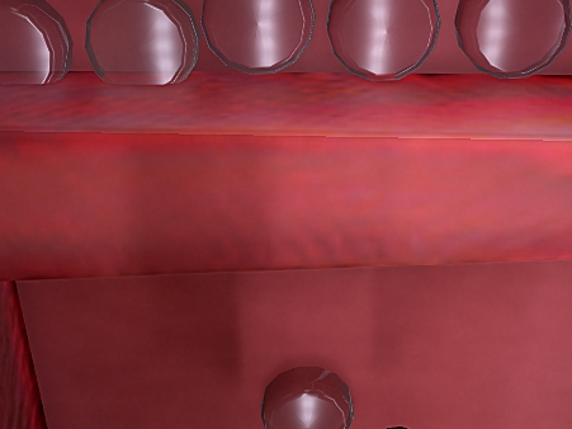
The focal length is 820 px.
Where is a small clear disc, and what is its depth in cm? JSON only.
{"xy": [288, 411], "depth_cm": 12.3}
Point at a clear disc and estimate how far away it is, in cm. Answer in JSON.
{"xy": [24, 37], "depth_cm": 10.0}
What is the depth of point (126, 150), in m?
0.088
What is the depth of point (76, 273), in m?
0.094
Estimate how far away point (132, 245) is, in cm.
9.3
